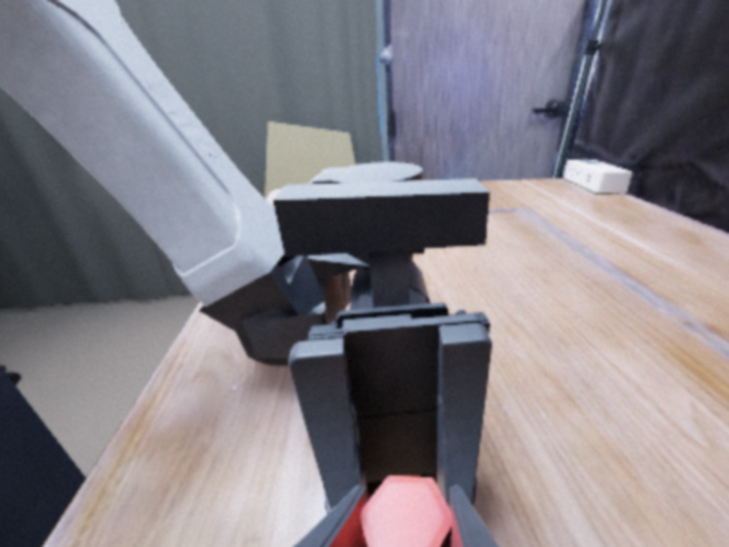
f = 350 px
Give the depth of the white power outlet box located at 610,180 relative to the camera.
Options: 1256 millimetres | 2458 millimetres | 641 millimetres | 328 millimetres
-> 641 millimetres
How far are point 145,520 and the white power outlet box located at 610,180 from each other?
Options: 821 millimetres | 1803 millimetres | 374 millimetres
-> 821 millimetres
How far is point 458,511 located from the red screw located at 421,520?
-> 14 millimetres
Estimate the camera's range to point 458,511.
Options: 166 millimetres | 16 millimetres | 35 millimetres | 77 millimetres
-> 77 millimetres
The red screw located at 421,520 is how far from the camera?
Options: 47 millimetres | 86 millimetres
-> 86 millimetres
